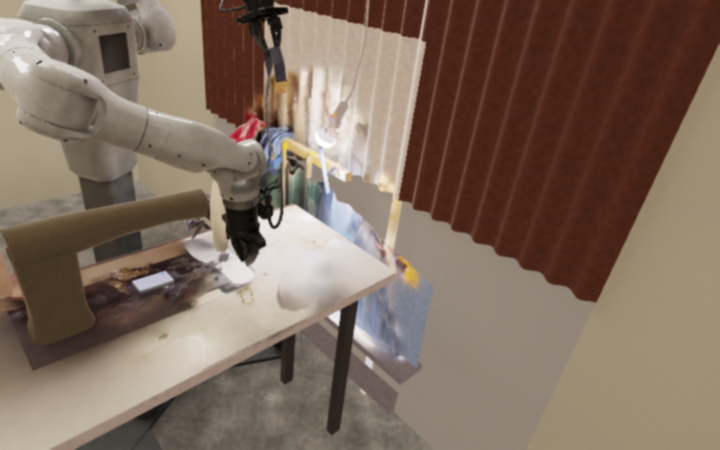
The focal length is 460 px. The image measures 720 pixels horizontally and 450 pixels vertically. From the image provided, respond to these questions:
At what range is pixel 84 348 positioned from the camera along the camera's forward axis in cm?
95.9

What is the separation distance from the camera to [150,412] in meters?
1.592

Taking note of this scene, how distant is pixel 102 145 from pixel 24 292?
1.348ft

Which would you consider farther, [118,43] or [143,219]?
[118,43]

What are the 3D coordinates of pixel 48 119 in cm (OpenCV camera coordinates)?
(-48.6, -16.4, 72.0)

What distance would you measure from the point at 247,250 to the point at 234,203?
11.8cm

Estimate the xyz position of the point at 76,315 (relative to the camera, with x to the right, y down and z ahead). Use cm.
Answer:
(-60.1, 19.2, 97.9)

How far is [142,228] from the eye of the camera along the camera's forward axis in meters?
1.018

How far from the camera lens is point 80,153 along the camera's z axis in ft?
3.786

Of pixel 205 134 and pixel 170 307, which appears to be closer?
pixel 205 134

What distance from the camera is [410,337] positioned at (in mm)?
1453

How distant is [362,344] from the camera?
1.544m

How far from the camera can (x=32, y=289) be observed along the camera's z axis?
0.893m

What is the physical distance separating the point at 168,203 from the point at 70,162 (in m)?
0.354

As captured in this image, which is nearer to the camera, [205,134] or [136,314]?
[205,134]

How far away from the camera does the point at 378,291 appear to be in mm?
1484

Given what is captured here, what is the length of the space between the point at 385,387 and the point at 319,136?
816 millimetres
